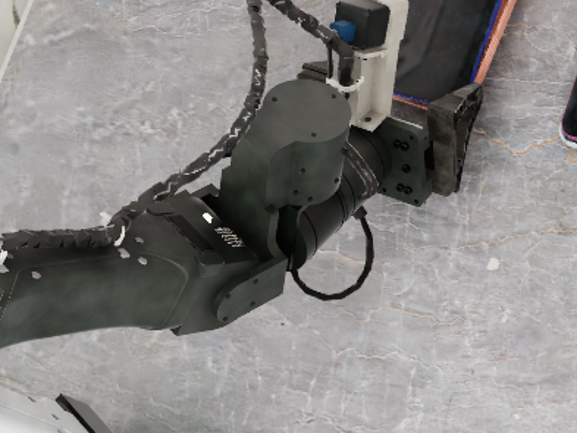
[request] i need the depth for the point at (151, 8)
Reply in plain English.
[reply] That's 5.2 feet.
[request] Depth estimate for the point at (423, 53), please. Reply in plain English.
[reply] 4.7 feet.
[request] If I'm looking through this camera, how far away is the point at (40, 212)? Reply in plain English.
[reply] 5.2 feet.
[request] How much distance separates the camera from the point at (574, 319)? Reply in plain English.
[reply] I'd estimate 4.5 feet.
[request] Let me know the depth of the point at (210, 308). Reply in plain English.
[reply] I'd estimate 4.2 feet.
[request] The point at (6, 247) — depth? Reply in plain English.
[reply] The point at (6, 247) sits about 3.8 feet away.
